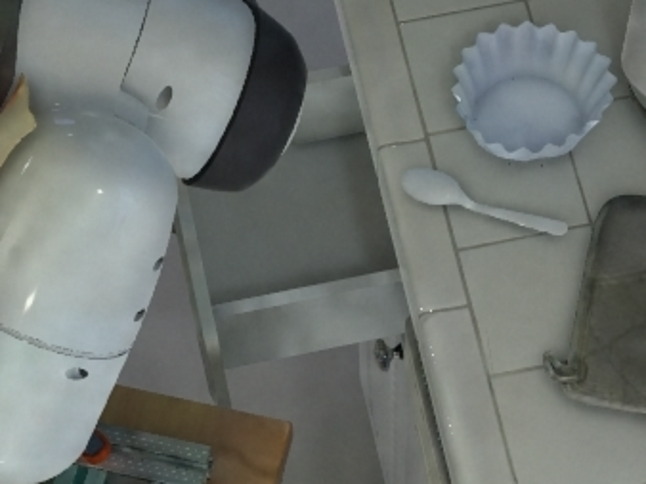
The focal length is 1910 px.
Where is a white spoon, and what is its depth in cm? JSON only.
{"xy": [430, 192], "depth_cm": 153.2}
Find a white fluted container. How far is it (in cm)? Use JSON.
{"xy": [524, 81], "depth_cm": 158.3}
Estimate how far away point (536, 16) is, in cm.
161.0
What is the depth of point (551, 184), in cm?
154.6
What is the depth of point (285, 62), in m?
1.044
